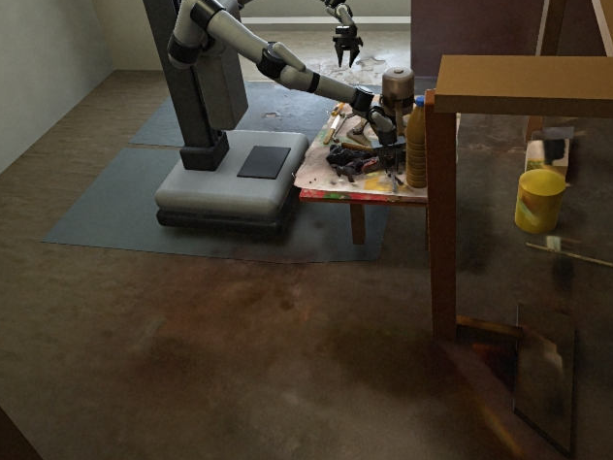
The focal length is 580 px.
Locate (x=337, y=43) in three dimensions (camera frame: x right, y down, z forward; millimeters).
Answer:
(112, -686, 2110)

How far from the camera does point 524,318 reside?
1.677 m

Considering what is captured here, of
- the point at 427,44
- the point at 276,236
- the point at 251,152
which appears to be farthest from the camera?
the point at 427,44

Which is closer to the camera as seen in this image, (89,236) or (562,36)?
(89,236)

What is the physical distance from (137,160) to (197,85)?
80.5 centimetres

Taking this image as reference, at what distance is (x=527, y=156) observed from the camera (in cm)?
220.3

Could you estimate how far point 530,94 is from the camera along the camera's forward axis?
1095 millimetres

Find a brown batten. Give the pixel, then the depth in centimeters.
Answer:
(478, 326), 166.3 centimeters

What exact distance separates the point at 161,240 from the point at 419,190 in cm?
99.8

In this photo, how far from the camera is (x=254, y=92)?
2.998m

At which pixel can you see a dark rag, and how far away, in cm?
(332, 158), 190.2 cm

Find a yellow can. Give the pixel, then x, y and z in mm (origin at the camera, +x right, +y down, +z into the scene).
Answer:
[537,210], at (768, -67, 1910)

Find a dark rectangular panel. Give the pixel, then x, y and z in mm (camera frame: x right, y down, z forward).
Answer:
(535, 408), at (580, 450, 1464)

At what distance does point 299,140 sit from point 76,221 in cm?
94.9

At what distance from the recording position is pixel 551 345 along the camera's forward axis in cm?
159.7

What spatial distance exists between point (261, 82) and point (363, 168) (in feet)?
4.709

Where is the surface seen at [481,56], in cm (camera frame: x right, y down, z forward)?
(37.8, -37.4, 123.6)

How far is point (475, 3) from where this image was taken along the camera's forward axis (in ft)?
8.681

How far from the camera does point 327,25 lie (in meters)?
3.491

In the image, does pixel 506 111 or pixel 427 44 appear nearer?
pixel 506 111

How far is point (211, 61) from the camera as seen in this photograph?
1814mm
